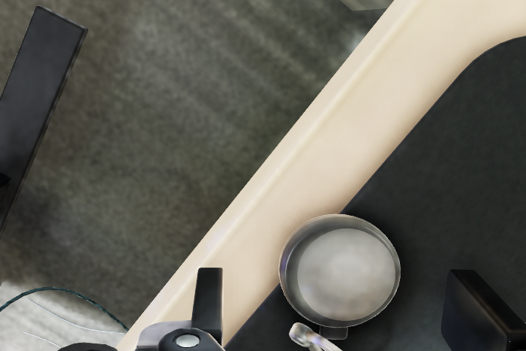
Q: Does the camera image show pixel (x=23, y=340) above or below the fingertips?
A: below
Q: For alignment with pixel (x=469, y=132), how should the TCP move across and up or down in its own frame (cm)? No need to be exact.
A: right 4 cm, then up 4 cm
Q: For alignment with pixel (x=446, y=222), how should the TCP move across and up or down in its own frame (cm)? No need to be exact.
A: right 4 cm, then up 2 cm
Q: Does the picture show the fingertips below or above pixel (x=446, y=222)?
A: below
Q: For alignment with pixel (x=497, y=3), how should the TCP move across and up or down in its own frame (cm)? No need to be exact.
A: right 5 cm, then up 8 cm
